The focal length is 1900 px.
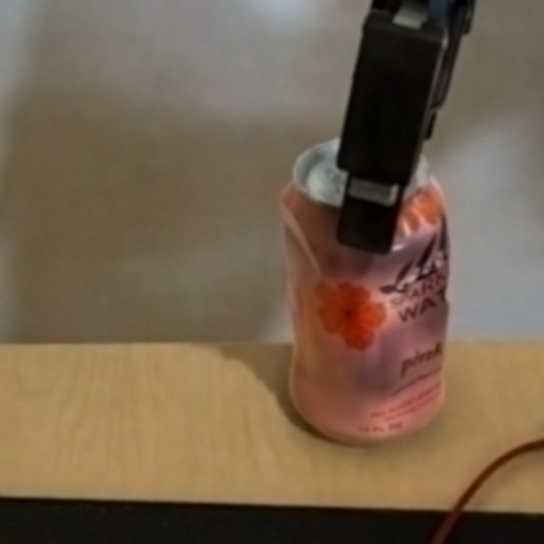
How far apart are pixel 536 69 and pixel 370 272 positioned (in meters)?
0.46

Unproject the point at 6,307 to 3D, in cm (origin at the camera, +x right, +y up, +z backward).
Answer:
(-17.4, -2.3, -124.8)

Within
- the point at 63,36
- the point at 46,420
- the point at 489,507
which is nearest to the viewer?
the point at 489,507

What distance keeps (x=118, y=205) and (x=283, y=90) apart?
132 mm

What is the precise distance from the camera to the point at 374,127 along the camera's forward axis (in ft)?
2.15

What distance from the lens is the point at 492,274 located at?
4.069 ft

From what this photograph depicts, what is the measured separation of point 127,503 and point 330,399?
92 millimetres

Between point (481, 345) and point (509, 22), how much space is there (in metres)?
0.34

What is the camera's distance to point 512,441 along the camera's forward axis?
2.624 feet

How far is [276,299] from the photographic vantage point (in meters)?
1.25

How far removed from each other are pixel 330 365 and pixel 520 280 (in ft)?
1.62

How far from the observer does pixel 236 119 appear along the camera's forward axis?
3.859ft

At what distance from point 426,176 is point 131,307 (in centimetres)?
52.8

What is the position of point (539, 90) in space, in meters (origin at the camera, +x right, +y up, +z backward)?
(0.164, 0.111, -1.169)

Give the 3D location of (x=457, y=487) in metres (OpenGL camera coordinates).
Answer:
(0.075, -0.087, -0.775)

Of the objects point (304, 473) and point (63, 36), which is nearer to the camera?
point (304, 473)

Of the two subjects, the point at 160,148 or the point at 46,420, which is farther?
the point at 160,148

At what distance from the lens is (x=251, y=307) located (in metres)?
1.25

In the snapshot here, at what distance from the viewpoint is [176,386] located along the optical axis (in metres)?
0.83

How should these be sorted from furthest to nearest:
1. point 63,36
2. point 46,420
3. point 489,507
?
point 63,36 → point 46,420 → point 489,507

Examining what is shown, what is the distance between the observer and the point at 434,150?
1.19m

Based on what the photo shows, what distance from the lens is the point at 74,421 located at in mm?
813
